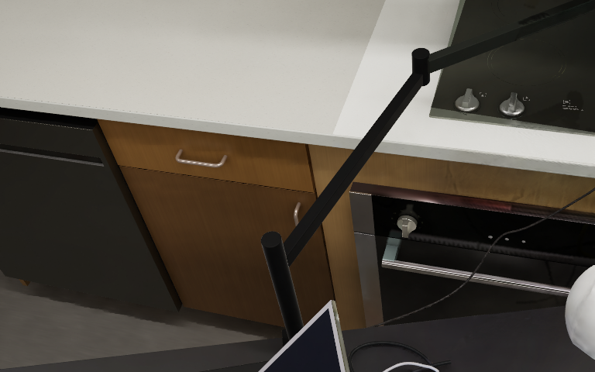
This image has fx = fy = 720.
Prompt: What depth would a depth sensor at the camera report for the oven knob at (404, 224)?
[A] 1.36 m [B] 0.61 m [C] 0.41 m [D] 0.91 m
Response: [A] 1.36 m

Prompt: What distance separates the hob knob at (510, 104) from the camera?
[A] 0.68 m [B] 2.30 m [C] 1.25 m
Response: [C] 1.25 m

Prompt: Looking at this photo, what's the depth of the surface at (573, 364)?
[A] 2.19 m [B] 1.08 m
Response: [B] 1.08 m

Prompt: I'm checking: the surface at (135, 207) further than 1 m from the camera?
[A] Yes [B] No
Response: [A] Yes

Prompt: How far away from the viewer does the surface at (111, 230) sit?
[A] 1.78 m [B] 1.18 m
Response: [A] 1.78 m

